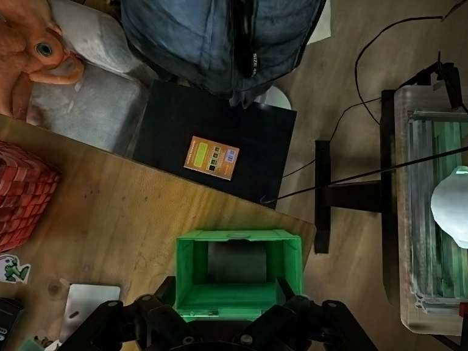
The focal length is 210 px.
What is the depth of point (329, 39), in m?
1.30
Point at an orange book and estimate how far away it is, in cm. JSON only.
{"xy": [216, 157], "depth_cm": 83.8}
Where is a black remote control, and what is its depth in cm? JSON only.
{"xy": [1, 333], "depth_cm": 27.3}
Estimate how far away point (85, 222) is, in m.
0.30
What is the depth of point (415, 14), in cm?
130.3
